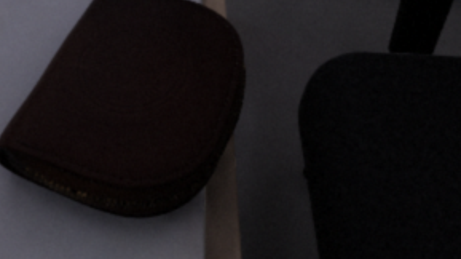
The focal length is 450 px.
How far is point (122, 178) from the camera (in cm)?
17.1
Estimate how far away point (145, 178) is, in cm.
17.3
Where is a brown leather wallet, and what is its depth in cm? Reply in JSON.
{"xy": [155, 104], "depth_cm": 19.3}
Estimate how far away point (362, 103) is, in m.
0.510
